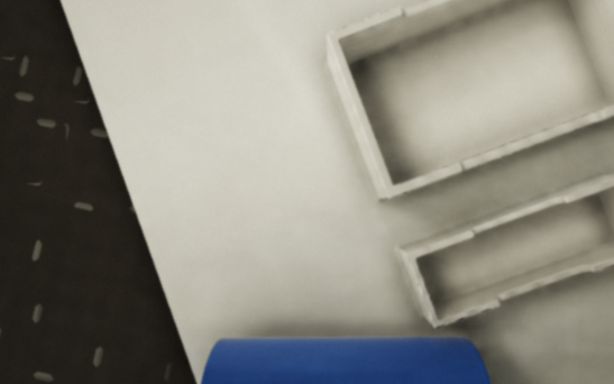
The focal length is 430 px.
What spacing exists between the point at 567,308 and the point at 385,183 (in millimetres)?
61

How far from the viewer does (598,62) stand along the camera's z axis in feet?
0.352

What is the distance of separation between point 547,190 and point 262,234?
0.246ft

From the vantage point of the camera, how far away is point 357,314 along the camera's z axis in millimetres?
111

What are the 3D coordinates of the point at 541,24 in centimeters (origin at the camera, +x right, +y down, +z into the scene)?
(6.1, -4.3, 11.0)

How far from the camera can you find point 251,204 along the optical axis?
0.374 ft

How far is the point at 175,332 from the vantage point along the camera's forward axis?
0.398 ft

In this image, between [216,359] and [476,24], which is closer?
[216,359]

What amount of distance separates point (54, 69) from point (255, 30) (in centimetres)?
6.1

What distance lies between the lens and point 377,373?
8.5 cm

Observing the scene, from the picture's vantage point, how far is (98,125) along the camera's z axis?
4.89 inches

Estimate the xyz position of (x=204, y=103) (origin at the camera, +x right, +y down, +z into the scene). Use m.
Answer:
(-0.028, -0.024, 0.115)

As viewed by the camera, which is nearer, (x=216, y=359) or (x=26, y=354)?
(x=216, y=359)

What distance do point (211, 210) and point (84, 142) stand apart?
0.147 ft

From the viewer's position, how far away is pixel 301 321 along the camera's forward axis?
0.112 metres

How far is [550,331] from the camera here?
0.108m

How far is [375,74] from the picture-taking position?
0.369 ft

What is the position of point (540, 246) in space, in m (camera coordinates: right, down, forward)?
(0.060, 0.014, 0.109)

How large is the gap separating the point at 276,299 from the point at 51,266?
0.220ft

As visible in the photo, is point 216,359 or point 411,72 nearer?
point 216,359

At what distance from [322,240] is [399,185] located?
0.097ft
